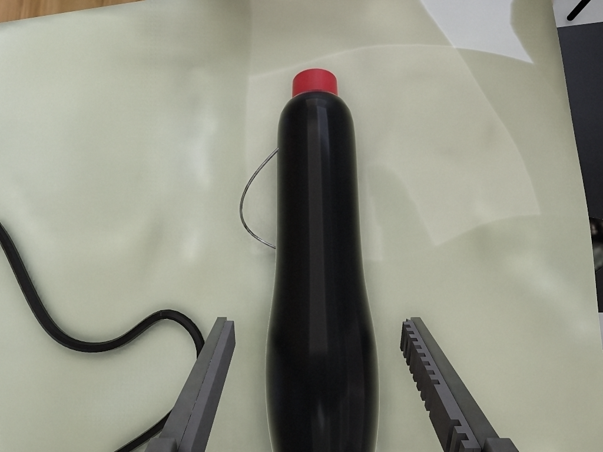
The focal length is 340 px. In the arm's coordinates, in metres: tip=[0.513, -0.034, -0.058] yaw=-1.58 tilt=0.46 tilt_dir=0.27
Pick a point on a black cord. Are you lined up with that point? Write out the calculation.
Black cord: pixel (43, 315)
Where the gripper would land: (323, 320)
Offset right in the picture: about -0.146 m
Offset up in the picture: about 0.000 m
Picture right, in the arm's axes = (cos(yaw), sin(yaw)) = (cos(-1.58), sin(-1.58)) = (-0.009, -1.000)
Picture up, in the arm's axes = (-sin(yaw), cos(yaw)) = (1.000, -0.009)
Move = offset right * picture right + offset up * picture up = -0.146 * (-0.009, -1.000) + 0.000 * (1.000, -0.009) = (0.001, 0.146) m
New position = tip + move = (0.513, -0.034) + (0.001, 0.146) = (0.514, 0.112) m
Distance to move = sqrt(0.001^2 + 0.146^2) = 0.146 m
Lined up (within 0.02 m)? 0.146 >= 0.02, so no
